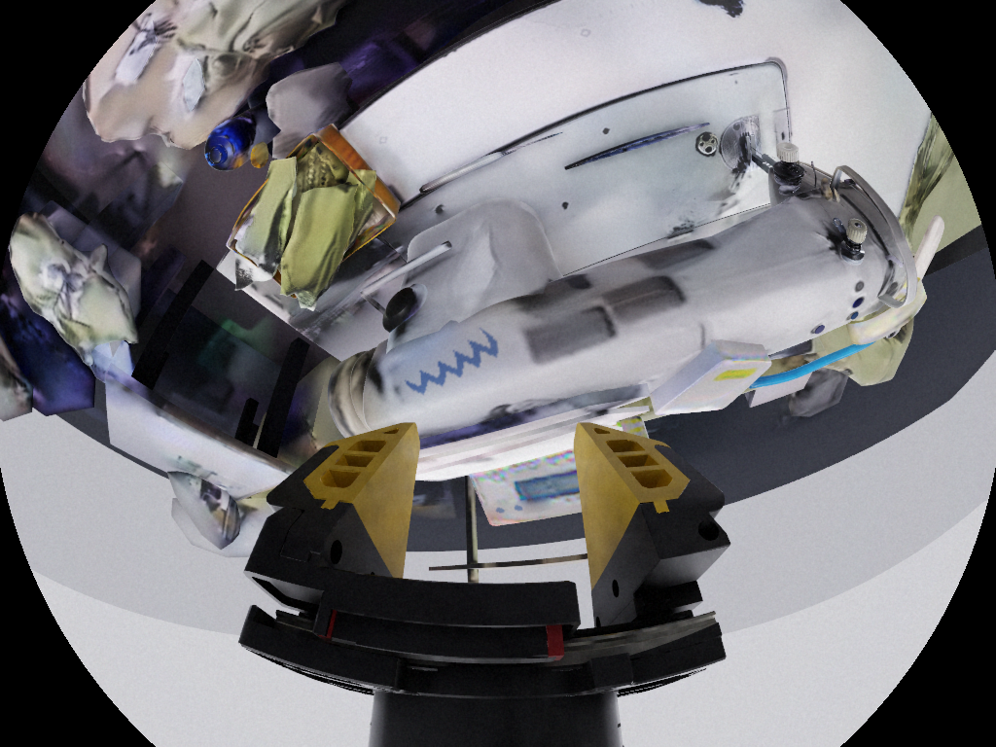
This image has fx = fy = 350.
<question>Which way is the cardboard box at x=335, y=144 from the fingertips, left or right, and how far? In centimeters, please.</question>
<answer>left by 14 cm</answer>
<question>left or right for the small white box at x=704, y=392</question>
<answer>right</answer>
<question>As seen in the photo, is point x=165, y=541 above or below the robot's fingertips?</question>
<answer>below</answer>
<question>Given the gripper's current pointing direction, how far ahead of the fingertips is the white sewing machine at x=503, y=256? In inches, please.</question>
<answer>around 7 in</answer>
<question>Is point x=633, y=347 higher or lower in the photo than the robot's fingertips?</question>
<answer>higher</answer>
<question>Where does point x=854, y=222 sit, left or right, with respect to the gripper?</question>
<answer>right</answer>
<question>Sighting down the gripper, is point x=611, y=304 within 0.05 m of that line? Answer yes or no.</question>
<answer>no</answer>
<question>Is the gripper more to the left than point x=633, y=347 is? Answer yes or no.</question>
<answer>yes</answer>
